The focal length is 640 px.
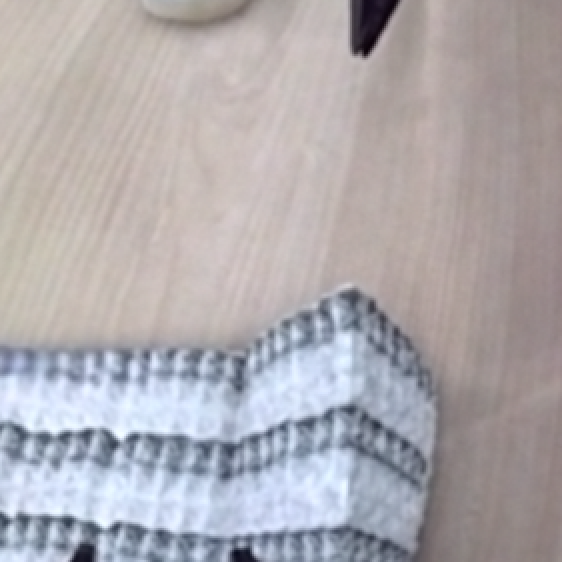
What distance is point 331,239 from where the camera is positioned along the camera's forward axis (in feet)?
0.927

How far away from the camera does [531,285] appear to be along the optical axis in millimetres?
267

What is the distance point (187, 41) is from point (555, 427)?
279 millimetres

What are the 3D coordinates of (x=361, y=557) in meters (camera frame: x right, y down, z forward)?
(0.025, 0.077, 0.170)

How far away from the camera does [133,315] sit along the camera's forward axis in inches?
10.63

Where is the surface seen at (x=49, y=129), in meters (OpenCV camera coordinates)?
(-0.123, -0.088, 0.333)

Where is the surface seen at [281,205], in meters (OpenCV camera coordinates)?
(0.001, -0.035, 0.293)

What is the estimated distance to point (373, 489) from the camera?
0.601 feet

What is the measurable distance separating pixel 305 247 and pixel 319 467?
0.395ft

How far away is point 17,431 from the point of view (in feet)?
0.777

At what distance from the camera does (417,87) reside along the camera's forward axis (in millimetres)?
327

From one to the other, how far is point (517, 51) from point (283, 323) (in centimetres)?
23.5

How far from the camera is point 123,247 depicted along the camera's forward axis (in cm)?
28.8

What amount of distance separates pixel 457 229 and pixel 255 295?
0.314 ft

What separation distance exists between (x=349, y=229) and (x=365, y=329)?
9.7 cm

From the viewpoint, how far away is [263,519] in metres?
0.201

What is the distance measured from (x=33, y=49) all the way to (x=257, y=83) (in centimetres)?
15.1

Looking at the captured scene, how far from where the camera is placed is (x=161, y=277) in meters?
0.278
